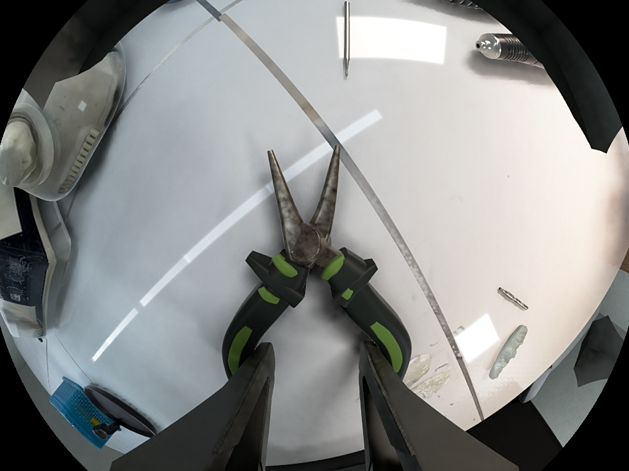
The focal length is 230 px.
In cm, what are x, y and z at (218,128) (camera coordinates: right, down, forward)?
(-3.7, -4.1, 7.5)

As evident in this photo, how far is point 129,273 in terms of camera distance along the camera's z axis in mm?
93

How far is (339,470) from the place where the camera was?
11.9 cm

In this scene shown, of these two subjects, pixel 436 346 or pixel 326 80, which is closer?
pixel 326 80

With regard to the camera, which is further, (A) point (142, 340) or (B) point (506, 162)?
(A) point (142, 340)

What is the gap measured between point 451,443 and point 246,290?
91mm

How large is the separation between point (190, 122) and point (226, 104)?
0.058 ft

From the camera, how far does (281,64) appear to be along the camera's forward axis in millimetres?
68

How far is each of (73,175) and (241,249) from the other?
10.2 centimetres

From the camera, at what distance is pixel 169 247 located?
0.289 feet

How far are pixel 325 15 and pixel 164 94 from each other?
0.077 meters

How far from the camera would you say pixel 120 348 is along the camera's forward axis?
0.111 metres

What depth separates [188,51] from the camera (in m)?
0.065

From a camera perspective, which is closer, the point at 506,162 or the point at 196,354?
the point at 506,162

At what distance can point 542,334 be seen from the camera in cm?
10.0

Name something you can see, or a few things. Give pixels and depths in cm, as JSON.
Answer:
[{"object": "thin metal rod", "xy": [346, 34], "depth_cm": 6.2}, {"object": "resin scrap", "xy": [429, 385], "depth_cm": 10.5}]

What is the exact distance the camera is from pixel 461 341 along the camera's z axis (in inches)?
3.85

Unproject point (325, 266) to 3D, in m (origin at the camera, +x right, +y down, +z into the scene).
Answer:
(0.004, 0.010, 0.074)
